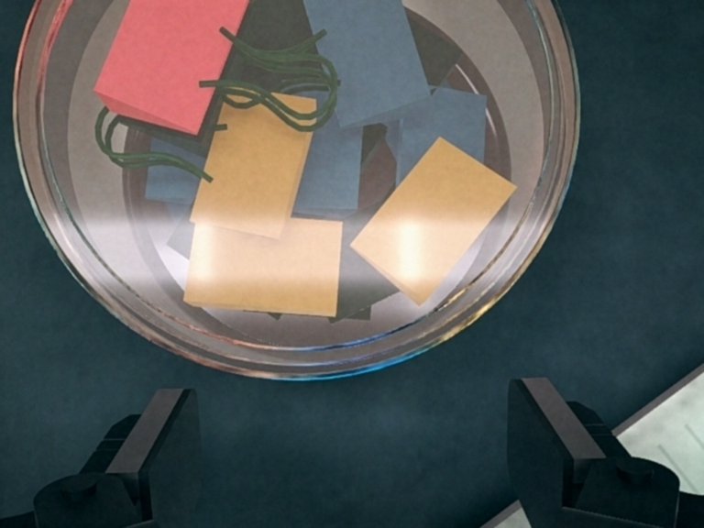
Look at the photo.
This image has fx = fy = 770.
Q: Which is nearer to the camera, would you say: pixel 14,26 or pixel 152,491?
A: Pixel 152,491
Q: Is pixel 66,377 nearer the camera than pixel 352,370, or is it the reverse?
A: Pixel 352,370
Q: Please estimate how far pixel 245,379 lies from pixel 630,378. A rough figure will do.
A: 0.10 metres
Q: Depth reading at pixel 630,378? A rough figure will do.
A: 0.19 metres
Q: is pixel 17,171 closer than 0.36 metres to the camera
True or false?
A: True
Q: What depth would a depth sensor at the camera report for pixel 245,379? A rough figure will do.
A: 0.19 metres
